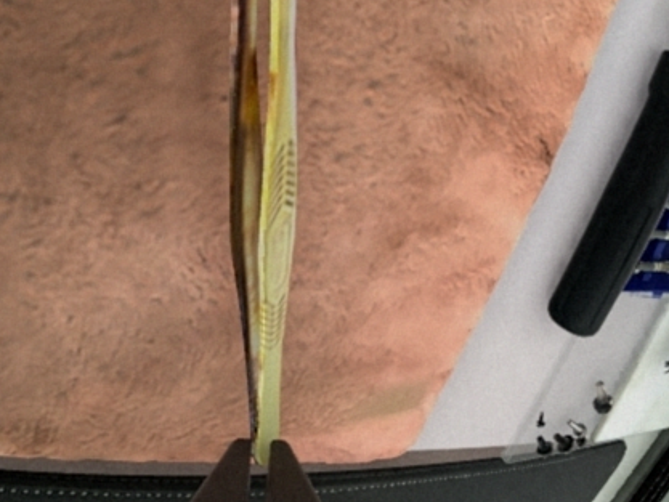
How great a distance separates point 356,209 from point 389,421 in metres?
0.068

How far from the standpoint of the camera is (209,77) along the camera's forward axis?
0.104 metres

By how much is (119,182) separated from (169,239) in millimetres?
15

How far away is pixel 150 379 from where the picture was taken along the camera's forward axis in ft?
0.415

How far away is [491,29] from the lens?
0.410 feet

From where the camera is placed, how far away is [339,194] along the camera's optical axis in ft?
0.415

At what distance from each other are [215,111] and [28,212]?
3.6cm

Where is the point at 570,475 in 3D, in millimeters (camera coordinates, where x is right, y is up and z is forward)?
(101, -95, 252)

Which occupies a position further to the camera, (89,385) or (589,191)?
(589,191)

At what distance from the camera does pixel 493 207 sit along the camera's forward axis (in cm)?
14.7

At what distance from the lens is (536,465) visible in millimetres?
231

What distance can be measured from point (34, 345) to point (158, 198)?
0.121 ft

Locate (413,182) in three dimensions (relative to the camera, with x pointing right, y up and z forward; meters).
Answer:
(0.016, 0.014, 0.133)

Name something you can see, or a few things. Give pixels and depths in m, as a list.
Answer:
- gold tweezers [262,287]: 0.084 m
- black handled screwdriver [637,183]: 0.158 m

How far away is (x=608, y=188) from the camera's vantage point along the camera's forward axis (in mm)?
166

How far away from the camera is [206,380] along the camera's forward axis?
13.3cm

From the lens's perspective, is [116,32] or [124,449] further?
[124,449]
